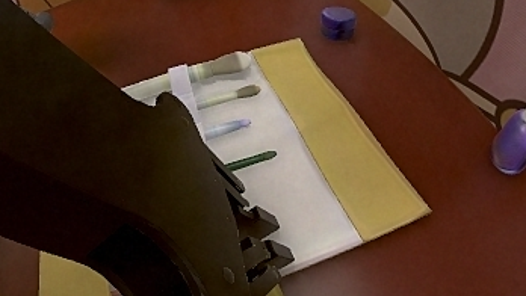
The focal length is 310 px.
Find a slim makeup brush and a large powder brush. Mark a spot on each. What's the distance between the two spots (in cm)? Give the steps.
Slim makeup brush: pixel (218, 100), depth ≈ 20.7 cm
Large powder brush: pixel (241, 59), depth ≈ 22.8 cm
Difference in the image plane ≈ 3.8 cm
Depth difference = 22.8 - 20.7 = 2.1 cm
Distance = sqrt(difference in the image plane^2 + depth difference^2) = sqrt(3.8^2 + 2.1^2) = 4.3 cm
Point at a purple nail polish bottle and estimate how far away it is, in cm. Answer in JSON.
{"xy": [517, 133], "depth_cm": 16.0}
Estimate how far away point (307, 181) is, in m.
0.17
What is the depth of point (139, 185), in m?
0.06
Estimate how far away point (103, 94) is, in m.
0.07
